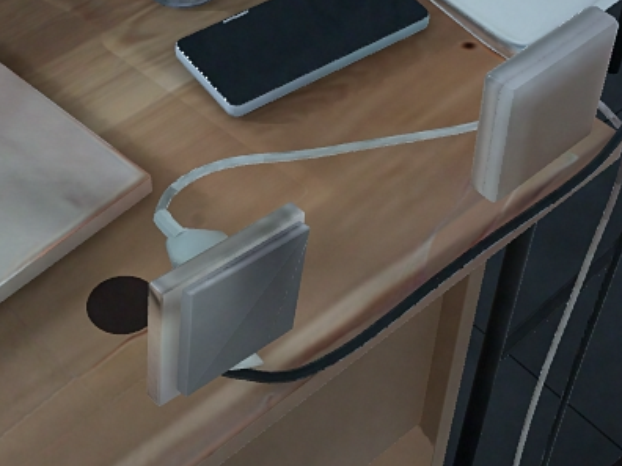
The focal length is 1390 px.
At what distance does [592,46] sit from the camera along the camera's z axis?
0.755 metres

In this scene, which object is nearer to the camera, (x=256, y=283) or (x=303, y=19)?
(x=256, y=283)

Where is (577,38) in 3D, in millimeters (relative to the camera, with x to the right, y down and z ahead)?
(144, -105, 751)

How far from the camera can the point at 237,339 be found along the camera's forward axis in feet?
2.274

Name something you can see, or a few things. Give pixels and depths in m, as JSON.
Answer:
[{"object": "black smartphone", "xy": [237, 49], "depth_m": 0.959}]

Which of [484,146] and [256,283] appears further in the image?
[484,146]

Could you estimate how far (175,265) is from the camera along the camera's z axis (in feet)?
2.208

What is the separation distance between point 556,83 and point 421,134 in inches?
5.51

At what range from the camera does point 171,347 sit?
0.668m

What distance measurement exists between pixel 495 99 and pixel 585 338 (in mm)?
483

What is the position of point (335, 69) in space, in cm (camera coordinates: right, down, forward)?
(1.7, -11.3, 96.3)

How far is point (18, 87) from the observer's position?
925 mm

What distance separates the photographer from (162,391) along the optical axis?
2.259ft

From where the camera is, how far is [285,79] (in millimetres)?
942

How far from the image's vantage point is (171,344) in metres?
0.666

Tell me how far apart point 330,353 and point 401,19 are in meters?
0.288

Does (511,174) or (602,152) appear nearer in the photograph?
(511,174)

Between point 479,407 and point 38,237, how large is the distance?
0.737 m
